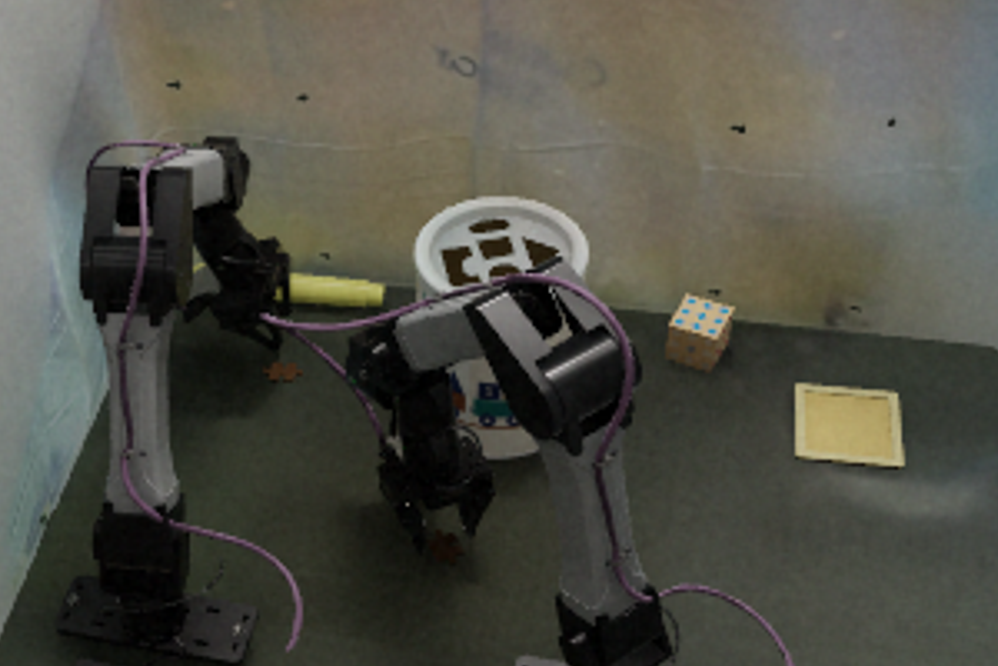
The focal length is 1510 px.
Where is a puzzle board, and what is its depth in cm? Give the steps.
Position in the image: (830, 421)
Opposite edges: (795, 421), (901, 431)
Size in pixels = √((901 - 795)² + (431 - 421)²) = 106 px
Real size ≈ 11.1 cm
Distance = focal length · real size / size in pixels = 1510 · 11.1 / 106 = 158.1 cm
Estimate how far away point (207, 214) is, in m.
1.619
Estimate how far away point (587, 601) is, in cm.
129.4
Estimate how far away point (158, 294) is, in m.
1.352
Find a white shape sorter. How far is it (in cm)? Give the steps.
Position in the image: (553, 231)
Opposite edges: (416, 251), (581, 232)
Size in pixels = √((581 - 416)² + (251 - 232)²) = 166 px
Real size ≈ 17.5 cm
Distance = focal length · real size / size in pixels = 1510 · 17.5 / 166 = 159.2 cm
